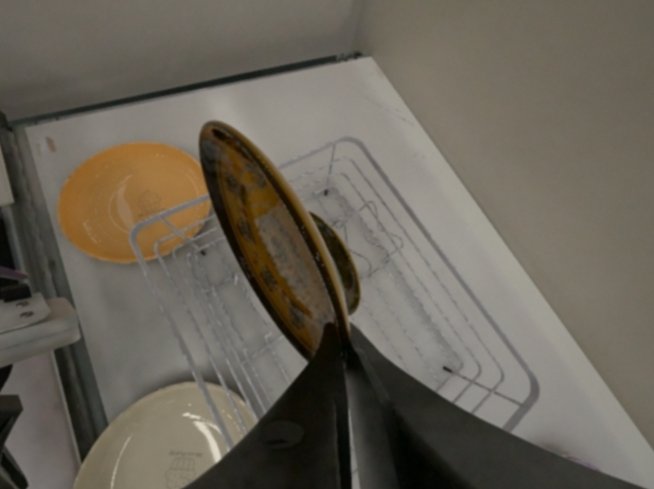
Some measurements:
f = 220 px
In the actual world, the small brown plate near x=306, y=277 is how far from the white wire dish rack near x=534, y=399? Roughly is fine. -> approximately 13 inches
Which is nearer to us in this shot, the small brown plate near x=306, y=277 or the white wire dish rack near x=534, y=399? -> the small brown plate
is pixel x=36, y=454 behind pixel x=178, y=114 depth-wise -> no
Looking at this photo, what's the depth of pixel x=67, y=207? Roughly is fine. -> approximately 12 inches
